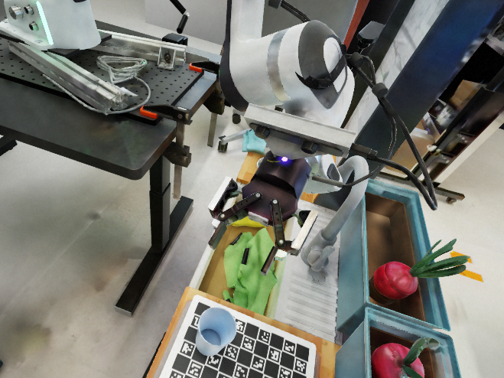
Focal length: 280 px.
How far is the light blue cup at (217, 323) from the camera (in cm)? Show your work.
True size ≈ 6.8 cm
Edges: (212, 355), (220, 307)
Apparent size = sqrt((220 - 212)^2 + (355 - 307)^2) = 49 px
Distance from the camera = focal length * true size / apparent size = 280 * 6.8 / 49 = 38.9 cm
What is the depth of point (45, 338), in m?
0.93
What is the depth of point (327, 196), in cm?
66.8
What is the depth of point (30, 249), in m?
1.13
